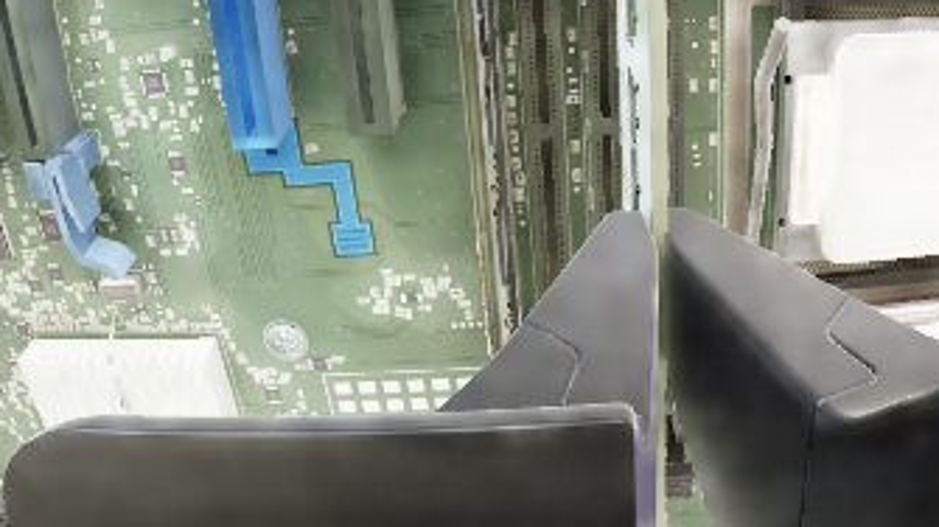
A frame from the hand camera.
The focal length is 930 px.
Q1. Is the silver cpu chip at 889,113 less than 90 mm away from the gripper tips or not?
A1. yes

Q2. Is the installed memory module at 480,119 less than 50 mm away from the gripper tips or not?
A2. yes

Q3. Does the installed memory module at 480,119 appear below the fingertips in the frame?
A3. no

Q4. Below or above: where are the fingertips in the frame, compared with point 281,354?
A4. above

